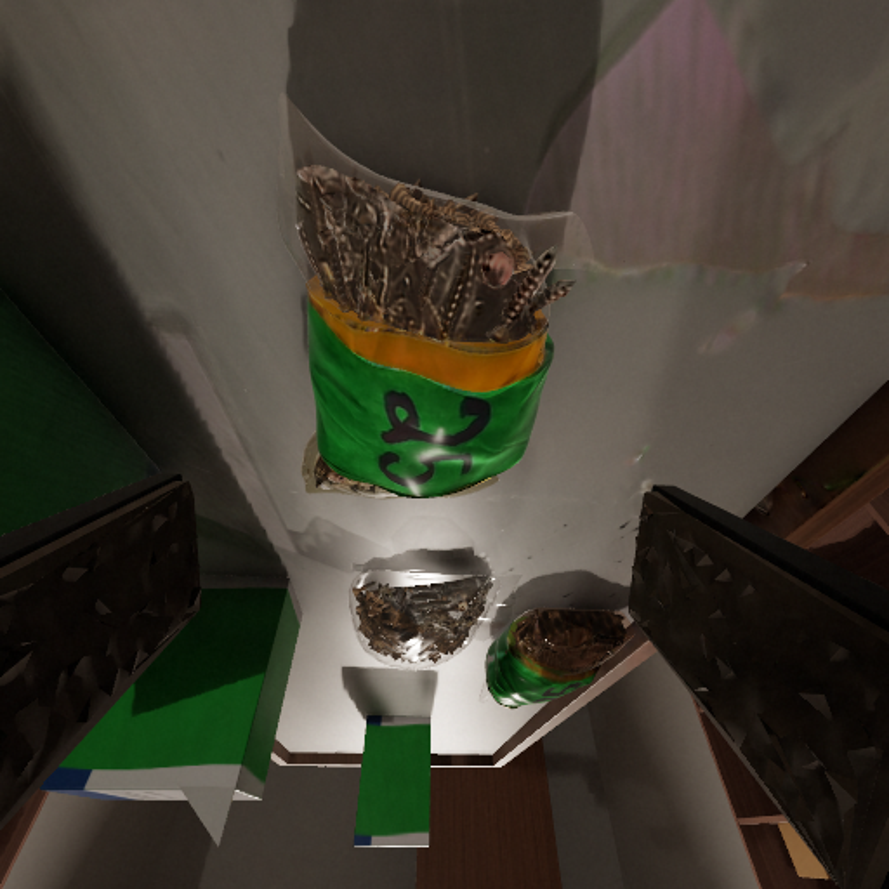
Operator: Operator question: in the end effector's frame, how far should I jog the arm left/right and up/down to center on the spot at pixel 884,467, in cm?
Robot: You'd move 18.7 cm to the right and 1.0 cm down.
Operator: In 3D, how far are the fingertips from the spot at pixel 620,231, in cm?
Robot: Something like 11.1 cm.
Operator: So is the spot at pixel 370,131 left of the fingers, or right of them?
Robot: Left, no doubt.
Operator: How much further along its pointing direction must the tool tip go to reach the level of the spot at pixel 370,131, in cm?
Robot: About 5.1 cm, forward only.
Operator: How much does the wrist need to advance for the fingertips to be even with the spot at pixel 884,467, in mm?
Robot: About 90 mm.
